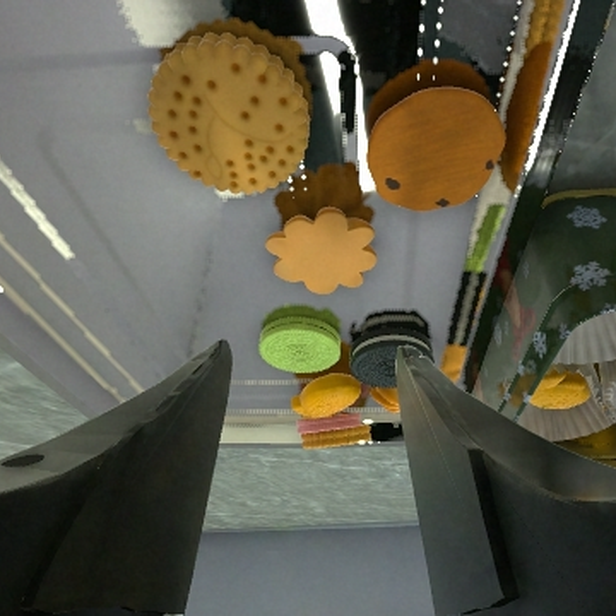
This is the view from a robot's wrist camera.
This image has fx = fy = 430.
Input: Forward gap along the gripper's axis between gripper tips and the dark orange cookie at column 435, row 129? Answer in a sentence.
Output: Only counting the approach direction, the dark orange cookie at column 435, row 129 is forward of the fingertip plane by 4.5 centimeters.
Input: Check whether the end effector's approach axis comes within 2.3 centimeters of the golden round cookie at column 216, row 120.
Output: No
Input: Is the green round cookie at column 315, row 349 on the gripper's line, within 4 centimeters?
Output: No
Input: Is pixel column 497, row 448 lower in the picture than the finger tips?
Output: Yes.
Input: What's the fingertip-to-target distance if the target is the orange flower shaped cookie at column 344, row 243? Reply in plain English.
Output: Straight-line range from the fingertips to the orange flower shaped cookie at column 344, row 243: 4.3 centimeters.
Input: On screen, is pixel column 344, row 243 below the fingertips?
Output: No.
